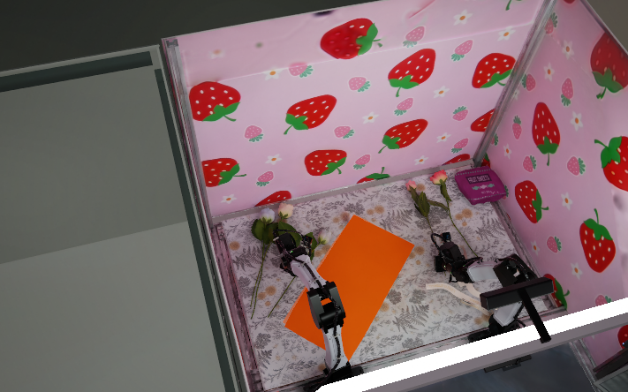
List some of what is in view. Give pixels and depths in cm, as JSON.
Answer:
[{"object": "pink rose stem", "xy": [439, 175], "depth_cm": 254.6}, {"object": "purple packet", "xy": [475, 180], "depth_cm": 255.0}, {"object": "ribbon", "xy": [455, 292], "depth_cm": 231.9}]

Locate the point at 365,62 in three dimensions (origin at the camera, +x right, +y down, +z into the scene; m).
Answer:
(0.168, -0.438, 1.987)

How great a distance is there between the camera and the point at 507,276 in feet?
6.234

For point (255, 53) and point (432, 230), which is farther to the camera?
point (432, 230)

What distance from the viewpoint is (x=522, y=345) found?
4.168ft

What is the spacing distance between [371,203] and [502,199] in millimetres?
567

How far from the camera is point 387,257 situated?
7.845ft

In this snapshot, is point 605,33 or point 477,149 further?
point 477,149

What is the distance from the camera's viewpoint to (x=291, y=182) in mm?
2447

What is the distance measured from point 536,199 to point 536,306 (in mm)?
406

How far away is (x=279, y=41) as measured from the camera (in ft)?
5.910

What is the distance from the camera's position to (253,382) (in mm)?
2126

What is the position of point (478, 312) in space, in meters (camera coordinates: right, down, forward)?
(0.618, 0.440, 2.284)

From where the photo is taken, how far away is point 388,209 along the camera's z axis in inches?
98.95

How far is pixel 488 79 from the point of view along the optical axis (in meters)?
2.260

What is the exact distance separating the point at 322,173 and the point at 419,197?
407 mm

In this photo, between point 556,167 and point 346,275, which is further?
point 346,275

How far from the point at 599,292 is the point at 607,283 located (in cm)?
6.4
